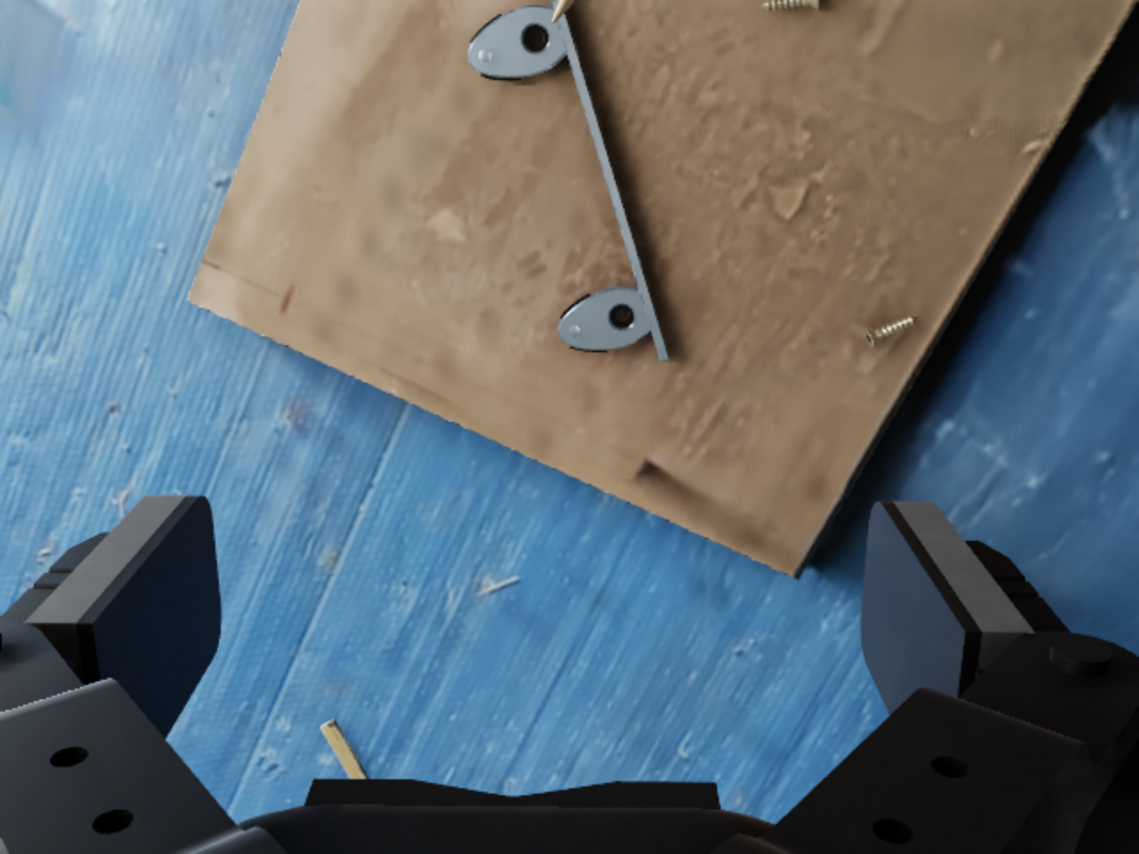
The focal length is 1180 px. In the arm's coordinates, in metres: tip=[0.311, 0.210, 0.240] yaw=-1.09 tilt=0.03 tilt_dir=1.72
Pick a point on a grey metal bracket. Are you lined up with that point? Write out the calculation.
Grey metal bracket: at (515, 56)
Where the gripper would land: (584, 243)
Offset right in the picture ≈ -0.022 m
Offset up in the picture ≈ 0.061 m
Picture right, in the arm's axes = (cos(yaw), sin(yaw)) = (cos(-1.09), sin(-1.09)) = (0.462, -0.887)
Picture up, in the arm's axes = (-sin(yaw), cos(yaw)) = (0.887, 0.462)
Move = offset right × picture right + offset up × picture up = -0.022 × (0.462, -0.887) + 0.061 × (0.887, 0.462) = (0.044, 0.048) m
New position = tip + move = (0.311, 0.210) + (0.044, 0.048) = (0.355, 0.258) m
Length of the move = √(0.044² + 0.048²) = 0.065 m
Lined up (within 0.02 m)? 0.065 ≥ 0.02, so no
